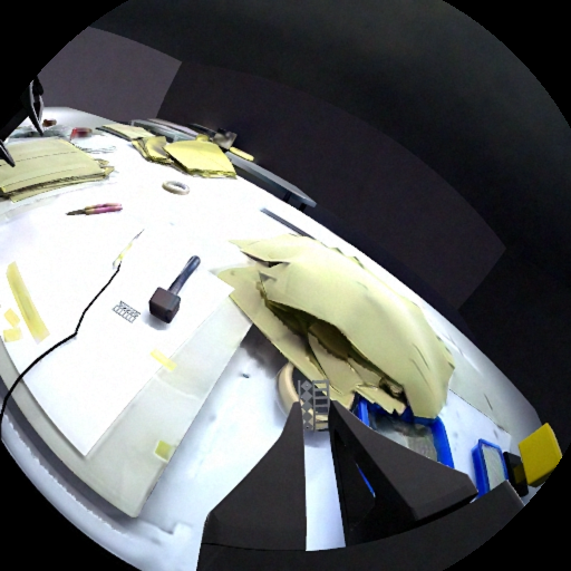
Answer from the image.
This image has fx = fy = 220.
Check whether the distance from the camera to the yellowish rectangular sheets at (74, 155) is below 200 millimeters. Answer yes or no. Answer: no
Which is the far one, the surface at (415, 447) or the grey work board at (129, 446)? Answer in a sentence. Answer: Between the surface at (415, 447) and the grey work board at (129, 446), the object deeper in the scene is the surface at (415, 447).
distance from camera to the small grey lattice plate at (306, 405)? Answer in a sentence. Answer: From the lens, the small grey lattice plate at (306, 405) is about 102 millimeters away.
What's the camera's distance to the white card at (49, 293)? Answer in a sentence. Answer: The camera is separated from the white card at (49, 293) by 139 millimeters.
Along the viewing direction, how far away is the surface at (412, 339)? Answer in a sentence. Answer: The distance between the camera and the surface at (412, 339) comes out to 370 millimeters.
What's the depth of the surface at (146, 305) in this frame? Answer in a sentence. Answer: The surface at (146, 305) is at a depth of 210 millimeters.
